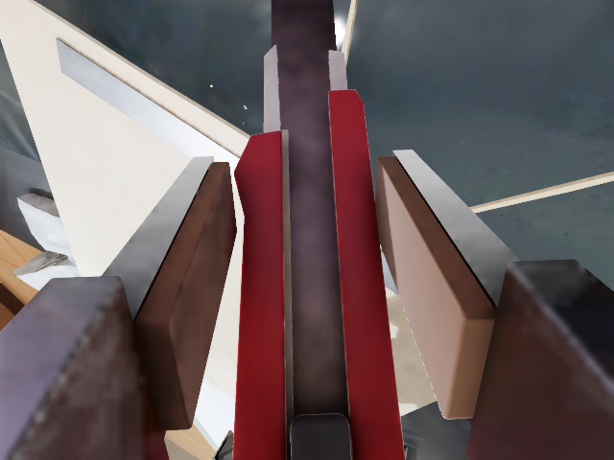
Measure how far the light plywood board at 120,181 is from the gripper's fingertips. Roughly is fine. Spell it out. thirty-two centimetres
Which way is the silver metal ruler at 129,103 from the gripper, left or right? left
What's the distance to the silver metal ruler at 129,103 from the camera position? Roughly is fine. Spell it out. twenty-eight centimetres
